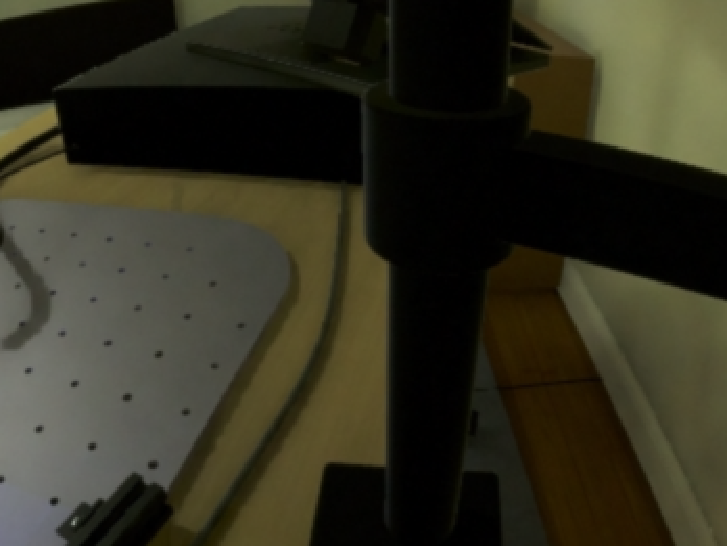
### For this image, is the camera closer to pixel (448,252) or not, when compared with pixel (412,467)? Reply YES or NO.
YES.

### What is the depth value of pixel (688,218)? Answer in cm.
Roughly 12.2 cm.

### Am I right that pixel (433,80) is closer to the camera than pixel (579,333), or not? Reply YES or NO.
YES.

### Report the point-to-point distance between pixel (579,333) and pixel (412,467). Answer in cm.
Roughly 179.2 cm.

### I'm wondering how far pixel (644,417) is from pixel (688,218). Answer in cm.
Roughly 147.3 cm.

